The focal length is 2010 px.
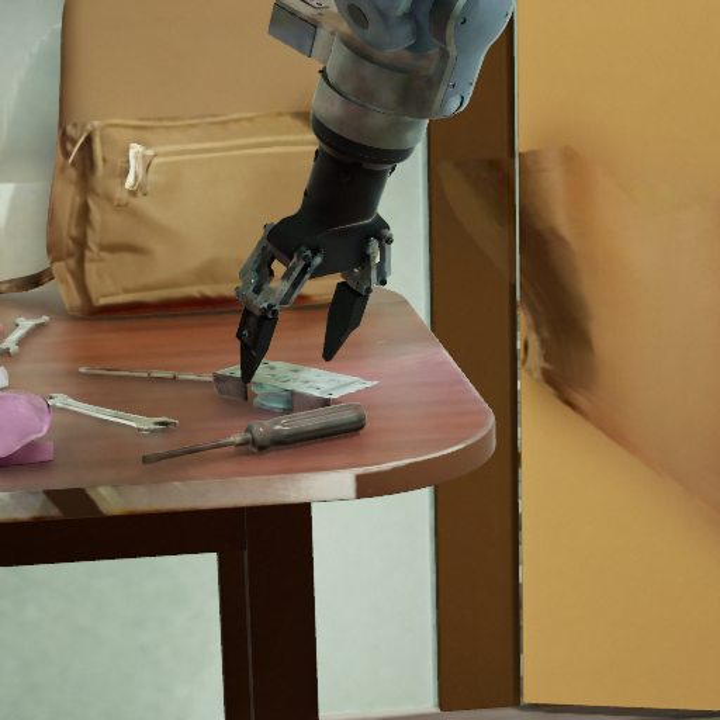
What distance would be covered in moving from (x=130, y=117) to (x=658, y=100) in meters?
0.49

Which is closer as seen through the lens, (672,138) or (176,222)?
(176,222)

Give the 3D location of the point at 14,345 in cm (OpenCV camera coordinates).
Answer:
(-26.8, -1.1, 156.5)

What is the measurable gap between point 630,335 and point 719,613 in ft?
0.95

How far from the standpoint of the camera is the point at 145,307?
65.29 inches

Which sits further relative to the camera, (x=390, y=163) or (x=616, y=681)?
(x=616, y=681)

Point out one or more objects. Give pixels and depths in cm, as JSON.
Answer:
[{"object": "thin metal rod", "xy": [118, 370], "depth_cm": 147.5}, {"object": "grey handled screwdriver", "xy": [331, 426], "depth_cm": 128.6}, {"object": "silver open-end wrench", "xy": [58, 402], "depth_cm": 138.7}]

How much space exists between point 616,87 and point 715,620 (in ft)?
1.72

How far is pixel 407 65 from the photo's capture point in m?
1.24

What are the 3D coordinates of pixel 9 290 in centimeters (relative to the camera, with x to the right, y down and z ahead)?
(-30.4, -6.0, 174.5)

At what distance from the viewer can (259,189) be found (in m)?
1.68

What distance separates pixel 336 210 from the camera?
1290 mm

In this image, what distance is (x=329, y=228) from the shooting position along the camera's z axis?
129.8 centimetres

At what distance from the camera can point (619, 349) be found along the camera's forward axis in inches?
74.73

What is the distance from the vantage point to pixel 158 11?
174.5cm

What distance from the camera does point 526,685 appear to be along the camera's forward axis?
199.4cm

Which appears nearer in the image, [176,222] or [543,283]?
[176,222]

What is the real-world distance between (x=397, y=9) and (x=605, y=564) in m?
0.90
